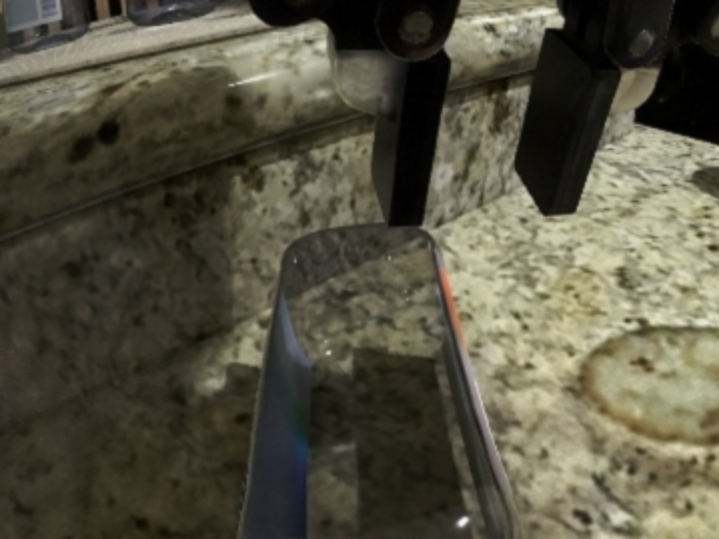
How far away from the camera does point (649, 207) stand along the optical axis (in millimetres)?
295

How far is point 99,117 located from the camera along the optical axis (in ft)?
0.572

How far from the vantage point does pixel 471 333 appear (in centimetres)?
22.9

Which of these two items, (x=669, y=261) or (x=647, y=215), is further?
(x=647, y=215)

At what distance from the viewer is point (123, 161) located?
0.599ft

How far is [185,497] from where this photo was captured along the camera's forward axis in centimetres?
17.6

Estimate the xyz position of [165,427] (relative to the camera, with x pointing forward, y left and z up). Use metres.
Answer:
(0.204, 0.079, -0.063)

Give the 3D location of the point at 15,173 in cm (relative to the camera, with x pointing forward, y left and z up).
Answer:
(16.1, 12.0, 2.6)

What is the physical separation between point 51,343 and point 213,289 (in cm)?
7.8

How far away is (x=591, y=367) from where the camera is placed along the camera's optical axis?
7.80 inches

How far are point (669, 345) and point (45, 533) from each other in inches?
9.97

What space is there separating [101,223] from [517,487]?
6.94 inches

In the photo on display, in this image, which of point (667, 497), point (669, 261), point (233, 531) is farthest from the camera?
point (669, 261)

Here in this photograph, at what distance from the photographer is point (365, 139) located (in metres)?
0.257

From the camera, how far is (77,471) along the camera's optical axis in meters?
0.187

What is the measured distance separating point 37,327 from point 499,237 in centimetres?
23.3

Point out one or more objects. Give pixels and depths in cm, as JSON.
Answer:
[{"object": "round mat", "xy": [201, 37], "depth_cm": 24.3}]
